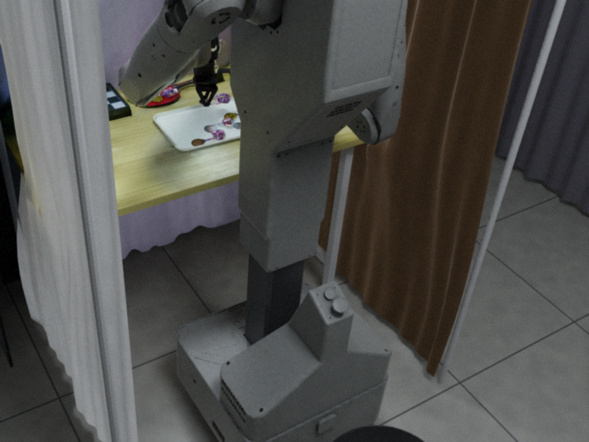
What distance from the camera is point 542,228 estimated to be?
10.632ft

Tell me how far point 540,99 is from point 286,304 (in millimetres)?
1842

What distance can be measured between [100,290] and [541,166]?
2.59 metres

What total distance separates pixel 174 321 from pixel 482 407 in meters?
1.12

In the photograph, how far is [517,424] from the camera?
239.9 cm

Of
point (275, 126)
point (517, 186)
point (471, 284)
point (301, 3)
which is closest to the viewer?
point (301, 3)

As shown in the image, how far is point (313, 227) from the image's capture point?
1.94 metres

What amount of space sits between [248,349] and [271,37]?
0.89 meters

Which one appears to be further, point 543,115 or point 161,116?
point 543,115

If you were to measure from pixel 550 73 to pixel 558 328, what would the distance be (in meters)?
1.17

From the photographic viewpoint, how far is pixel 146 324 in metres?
2.61

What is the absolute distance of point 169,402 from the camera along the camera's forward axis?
7.737ft

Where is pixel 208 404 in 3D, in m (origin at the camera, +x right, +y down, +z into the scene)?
(-0.256, 0.547, 2.164)

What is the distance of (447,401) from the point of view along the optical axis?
8.038ft

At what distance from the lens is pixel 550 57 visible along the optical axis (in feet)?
10.47

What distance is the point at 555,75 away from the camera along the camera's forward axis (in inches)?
126.07

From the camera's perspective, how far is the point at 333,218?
8.436ft

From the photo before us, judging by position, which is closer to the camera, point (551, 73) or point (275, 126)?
point (275, 126)

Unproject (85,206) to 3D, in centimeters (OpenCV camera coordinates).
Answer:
(-35.9, -2.4, 124.6)

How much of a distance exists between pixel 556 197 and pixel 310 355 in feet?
6.50

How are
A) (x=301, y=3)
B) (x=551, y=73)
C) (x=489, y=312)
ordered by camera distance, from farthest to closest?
(x=551, y=73), (x=489, y=312), (x=301, y=3)

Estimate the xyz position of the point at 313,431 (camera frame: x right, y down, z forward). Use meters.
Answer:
(0.054, 0.604, 2.089)
